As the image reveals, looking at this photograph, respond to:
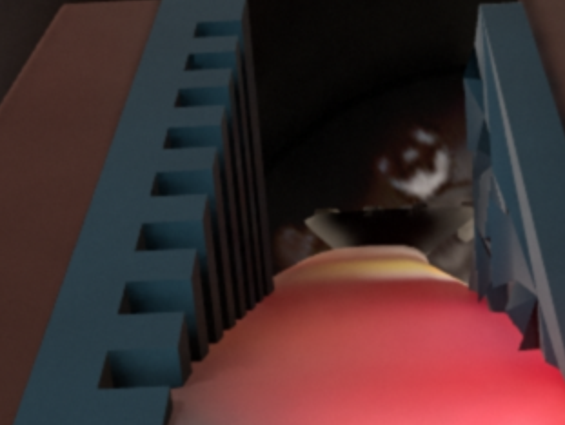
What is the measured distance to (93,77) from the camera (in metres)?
0.062

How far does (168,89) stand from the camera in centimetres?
5.9

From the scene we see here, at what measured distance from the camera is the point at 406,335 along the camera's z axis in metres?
0.050

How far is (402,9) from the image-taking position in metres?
0.214

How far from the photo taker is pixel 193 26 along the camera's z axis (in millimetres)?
66

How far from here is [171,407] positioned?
0.040 metres

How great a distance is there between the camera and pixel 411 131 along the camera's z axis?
0.241 metres

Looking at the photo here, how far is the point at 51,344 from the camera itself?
42 mm

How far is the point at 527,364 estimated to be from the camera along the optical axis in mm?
43
